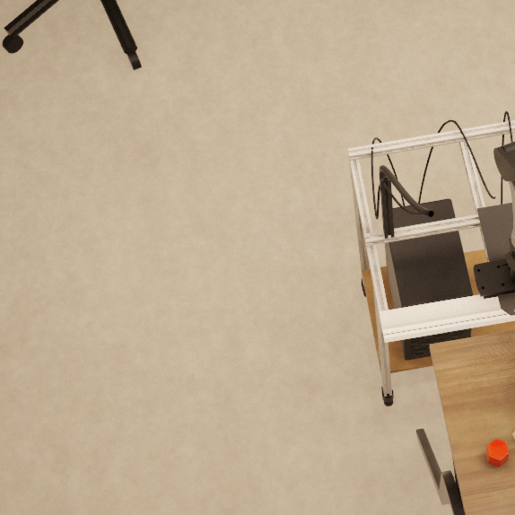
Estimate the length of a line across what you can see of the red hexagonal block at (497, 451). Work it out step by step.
Physical span ≈ 5.1 cm
Edge pixels: (493, 465), (501, 440)
Span in the image = sqrt((501 - 493)^2 + (465 - 440)^2) = 26 px
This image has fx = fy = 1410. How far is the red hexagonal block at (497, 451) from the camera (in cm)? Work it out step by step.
Depth = focal length * physical span / span in the image = 1410 * 5.1 / 26 = 276.6 cm
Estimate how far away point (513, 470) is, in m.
2.613
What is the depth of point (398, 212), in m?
3.182
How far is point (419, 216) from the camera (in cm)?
317.3
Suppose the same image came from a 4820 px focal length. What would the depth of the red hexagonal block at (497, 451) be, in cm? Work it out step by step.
Depth = focal length * physical span / span in the image = 4820 * 5.1 / 26 = 945.5 cm
